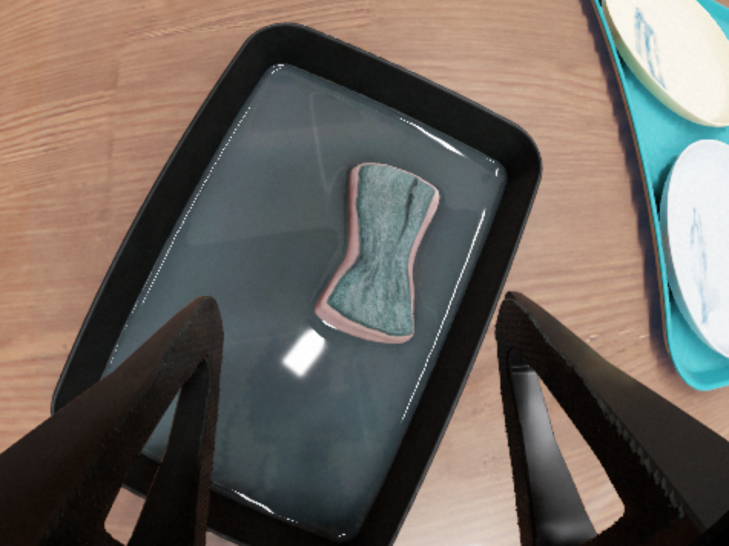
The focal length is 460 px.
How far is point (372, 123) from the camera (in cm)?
26.8
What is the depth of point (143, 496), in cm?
18.6
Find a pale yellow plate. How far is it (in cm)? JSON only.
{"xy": [688, 62], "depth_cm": 32.8}
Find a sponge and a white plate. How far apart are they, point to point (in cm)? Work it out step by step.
Sponge: at (359, 284), depth ≈ 23.8 cm
White plate: at (709, 194), depth ≈ 30.4 cm
Offset in the image plane ≈ 30.6 cm
Depth offset = 30.4 − 23.8 = 6.6 cm
Straight-line distance = √(offset in the image plane² + depth offset²) = √(30.6² + 6.6²) = 31.3 cm
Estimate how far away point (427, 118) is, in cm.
26.6
